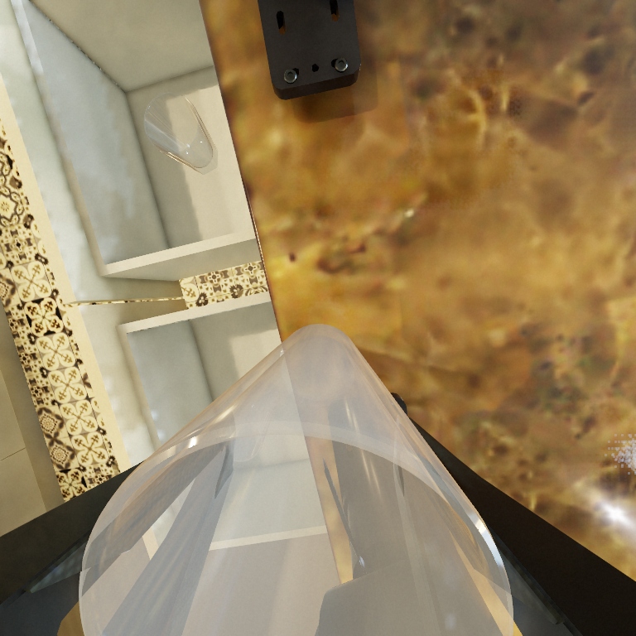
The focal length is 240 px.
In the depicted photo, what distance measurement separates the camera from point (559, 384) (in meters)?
0.228

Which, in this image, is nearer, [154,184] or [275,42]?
[275,42]

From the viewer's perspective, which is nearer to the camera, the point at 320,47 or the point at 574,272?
the point at 320,47

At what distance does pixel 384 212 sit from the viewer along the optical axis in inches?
8.56

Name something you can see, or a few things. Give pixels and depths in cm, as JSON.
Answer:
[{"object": "clear glass", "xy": [175, 132], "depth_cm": 36.8}]

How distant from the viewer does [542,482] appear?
241 millimetres

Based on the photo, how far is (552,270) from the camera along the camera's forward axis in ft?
0.710

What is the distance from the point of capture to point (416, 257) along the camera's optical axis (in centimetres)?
22.1

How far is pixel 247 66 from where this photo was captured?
209 millimetres

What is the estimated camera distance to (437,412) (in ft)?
0.780

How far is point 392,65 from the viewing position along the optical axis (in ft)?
0.666

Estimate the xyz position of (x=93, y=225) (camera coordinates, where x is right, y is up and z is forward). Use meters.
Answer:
(-0.280, 0.116, 0.296)

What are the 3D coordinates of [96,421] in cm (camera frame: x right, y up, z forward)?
(-128.4, -60.3, 137.1)

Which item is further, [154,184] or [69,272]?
[154,184]

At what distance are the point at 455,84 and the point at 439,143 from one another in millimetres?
47

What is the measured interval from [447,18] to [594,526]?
0.499m

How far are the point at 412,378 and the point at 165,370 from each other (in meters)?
0.351

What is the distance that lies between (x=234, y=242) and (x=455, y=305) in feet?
0.832
